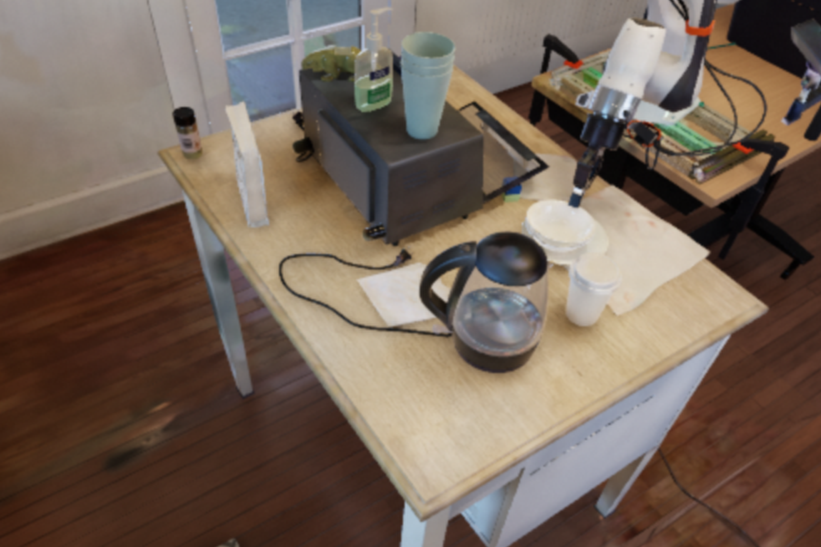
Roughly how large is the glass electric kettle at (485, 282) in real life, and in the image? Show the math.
Physical span ≈ 22.1 cm
Edge pixels: (475, 364), (491, 234)
Span in the image = √((491 − 475)² + (364 − 234)²) = 131 px
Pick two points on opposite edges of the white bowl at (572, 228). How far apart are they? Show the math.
Physical span ≈ 13.1 cm
Edge pixels: (528, 223), (595, 223)
Span in the image = 595 − 528 = 67 px
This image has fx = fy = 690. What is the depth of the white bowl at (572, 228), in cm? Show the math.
Distance from the camera = focal length × physical span / span in the image = 690 × 13.1 / 67 = 134.9 cm
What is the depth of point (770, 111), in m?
1.83
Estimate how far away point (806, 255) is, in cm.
259.1
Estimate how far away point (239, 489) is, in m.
1.99
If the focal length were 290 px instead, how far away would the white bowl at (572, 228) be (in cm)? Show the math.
Distance from the camera = focal length × physical span / span in the image = 290 × 13.1 / 67 = 56.7 cm
